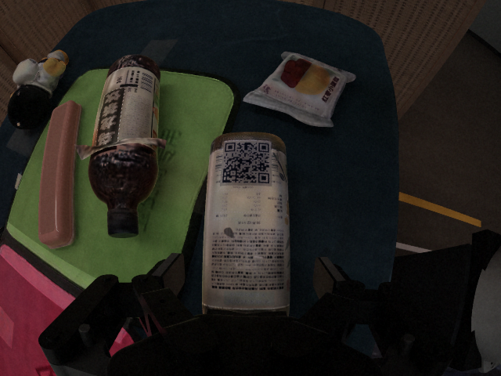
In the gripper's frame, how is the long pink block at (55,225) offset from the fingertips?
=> Left by 7.8 inches / up by 0.5 inches / forward by 1.0 inches.
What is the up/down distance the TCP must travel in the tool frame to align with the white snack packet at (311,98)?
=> Up by 5.4 inches.
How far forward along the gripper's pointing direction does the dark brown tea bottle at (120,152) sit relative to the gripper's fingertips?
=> 0.7 inches.
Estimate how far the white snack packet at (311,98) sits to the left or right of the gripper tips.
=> Right by 2.5 inches.
